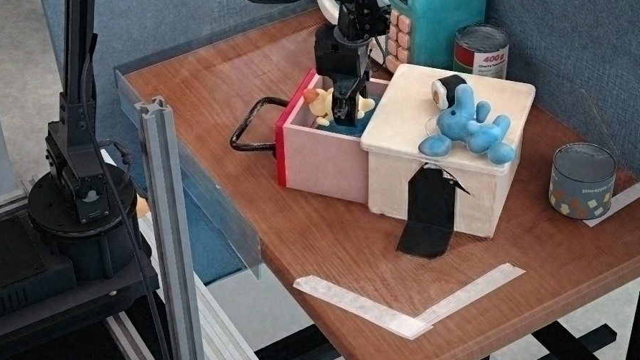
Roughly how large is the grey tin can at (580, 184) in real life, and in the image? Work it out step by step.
Real size ≈ 8.1 cm
Opposite edges: (575, 219), (588, 143)
Apparent size = √((588 - 575)² + (219 - 143)²) = 77 px
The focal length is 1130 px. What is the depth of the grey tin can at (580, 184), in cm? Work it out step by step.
Depth = focal length · real size / apparent size = 1130 · 8.1 / 77 = 118.9 cm
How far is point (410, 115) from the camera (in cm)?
115.4
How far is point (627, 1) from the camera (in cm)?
113.7
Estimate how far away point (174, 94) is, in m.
1.38
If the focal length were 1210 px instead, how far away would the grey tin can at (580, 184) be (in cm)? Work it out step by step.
Depth = focal length · real size / apparent size = 1210 · 8.1 / 77 = 127.3 cm
